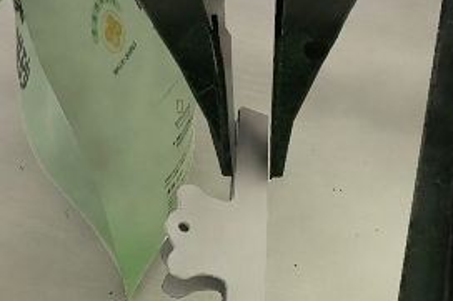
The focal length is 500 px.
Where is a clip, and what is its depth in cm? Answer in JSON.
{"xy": [195, 236], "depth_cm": 19.7}
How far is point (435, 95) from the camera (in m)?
0.578
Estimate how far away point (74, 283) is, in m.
0.430
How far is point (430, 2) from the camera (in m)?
0.661
